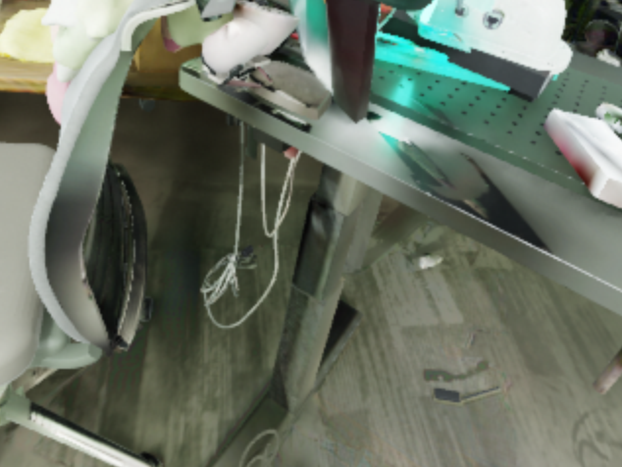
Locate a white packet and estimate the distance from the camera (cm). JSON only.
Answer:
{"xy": [609, 171], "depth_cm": 38.8}

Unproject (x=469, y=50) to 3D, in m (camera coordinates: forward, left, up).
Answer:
(0.504, -0.188, 0.218)

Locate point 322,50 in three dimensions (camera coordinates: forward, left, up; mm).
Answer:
(465, -16, 197)

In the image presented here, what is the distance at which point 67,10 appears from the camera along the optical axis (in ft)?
1.796

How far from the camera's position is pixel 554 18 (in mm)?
474

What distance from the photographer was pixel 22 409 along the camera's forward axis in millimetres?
1121

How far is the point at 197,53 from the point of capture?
38.58 inches

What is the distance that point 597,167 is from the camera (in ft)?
1.301

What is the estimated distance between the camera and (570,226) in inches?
15.63

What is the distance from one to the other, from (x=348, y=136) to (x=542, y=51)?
0.859ft

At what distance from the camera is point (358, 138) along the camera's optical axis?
1.458ft

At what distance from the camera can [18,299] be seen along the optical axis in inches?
29.29
